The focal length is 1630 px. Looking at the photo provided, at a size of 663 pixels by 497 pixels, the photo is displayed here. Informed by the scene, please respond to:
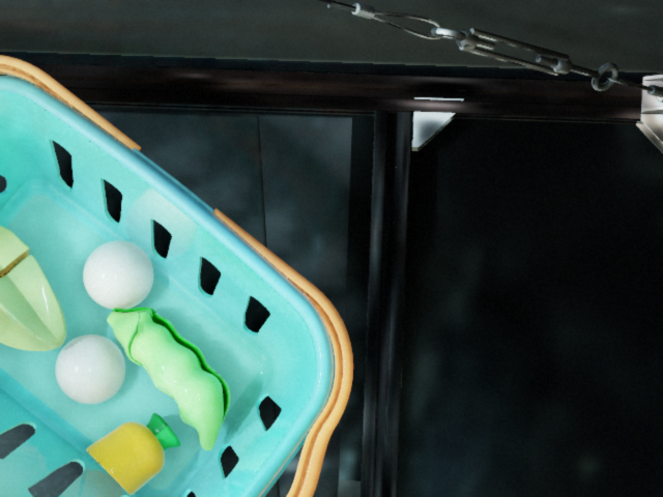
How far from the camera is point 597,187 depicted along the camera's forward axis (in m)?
0.904

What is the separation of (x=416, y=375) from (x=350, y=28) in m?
0.215

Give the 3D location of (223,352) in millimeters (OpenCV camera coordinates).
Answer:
(-60, 57, 899)

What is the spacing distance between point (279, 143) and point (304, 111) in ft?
0.076

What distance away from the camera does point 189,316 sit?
90.1 centimetres

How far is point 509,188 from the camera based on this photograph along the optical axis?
0.905m

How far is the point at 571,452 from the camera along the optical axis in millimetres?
894

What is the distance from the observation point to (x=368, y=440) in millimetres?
878

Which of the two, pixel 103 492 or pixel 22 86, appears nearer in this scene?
pixel 22 86

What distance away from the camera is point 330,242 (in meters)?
0.905

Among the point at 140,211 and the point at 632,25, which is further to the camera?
the point at 140,211

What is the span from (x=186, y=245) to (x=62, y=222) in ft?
0.363

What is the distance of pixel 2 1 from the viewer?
2.465ft

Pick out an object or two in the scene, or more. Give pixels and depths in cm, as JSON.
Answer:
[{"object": "green toy food", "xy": [22, 308], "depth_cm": 86.5}]

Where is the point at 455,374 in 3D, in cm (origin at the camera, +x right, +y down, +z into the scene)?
(6.8, 6.9, 89.9)

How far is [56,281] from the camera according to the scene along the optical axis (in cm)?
90.4

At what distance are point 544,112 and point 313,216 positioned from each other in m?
0.139

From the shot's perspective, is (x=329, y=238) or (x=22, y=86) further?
(x=329, y=238)
